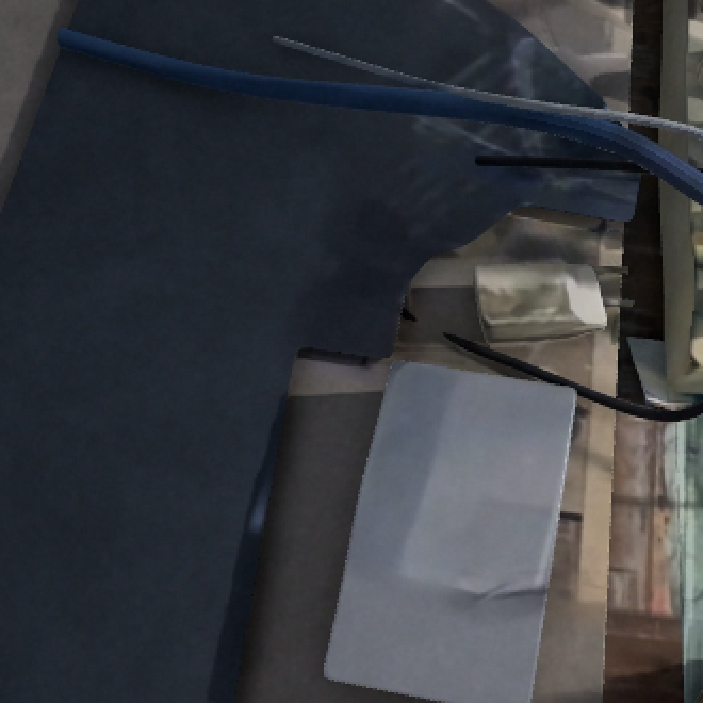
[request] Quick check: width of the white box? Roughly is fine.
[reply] 3 inches
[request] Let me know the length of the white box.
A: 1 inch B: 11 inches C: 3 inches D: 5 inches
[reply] D
